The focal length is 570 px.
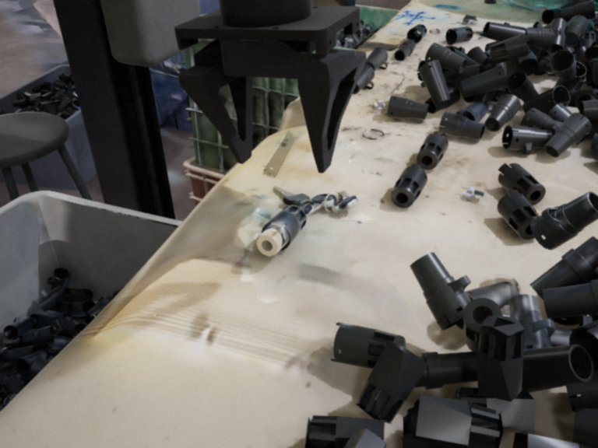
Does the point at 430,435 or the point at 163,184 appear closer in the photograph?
the point at 430,435

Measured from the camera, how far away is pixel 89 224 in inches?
35.77

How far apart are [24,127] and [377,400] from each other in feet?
4.660

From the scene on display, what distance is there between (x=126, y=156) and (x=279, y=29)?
2.891 ft

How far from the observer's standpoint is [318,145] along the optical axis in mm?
367

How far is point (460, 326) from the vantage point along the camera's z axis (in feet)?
1.249

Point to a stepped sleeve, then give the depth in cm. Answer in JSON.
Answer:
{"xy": [522, 134], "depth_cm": 58.3}

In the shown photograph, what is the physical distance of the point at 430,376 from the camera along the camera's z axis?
32.9 centimetres

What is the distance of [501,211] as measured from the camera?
0.485 m

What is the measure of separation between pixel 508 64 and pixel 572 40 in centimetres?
15.8

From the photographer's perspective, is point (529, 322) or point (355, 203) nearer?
point (529, 322)

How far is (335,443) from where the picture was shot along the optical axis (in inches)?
11.47

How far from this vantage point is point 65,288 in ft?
3.179

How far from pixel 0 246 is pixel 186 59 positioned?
80.6 cm

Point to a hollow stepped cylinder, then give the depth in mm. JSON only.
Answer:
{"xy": [403, 51], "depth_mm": 846}

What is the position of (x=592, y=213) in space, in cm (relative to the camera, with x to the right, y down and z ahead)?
(19.2, -0.7, 37.4)

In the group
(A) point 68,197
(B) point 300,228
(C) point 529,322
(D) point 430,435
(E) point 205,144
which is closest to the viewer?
(D) point 430,435

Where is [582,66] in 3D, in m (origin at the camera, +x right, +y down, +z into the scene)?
(0.330, -0.184, 0.664)

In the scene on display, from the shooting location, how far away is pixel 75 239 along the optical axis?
944 mm
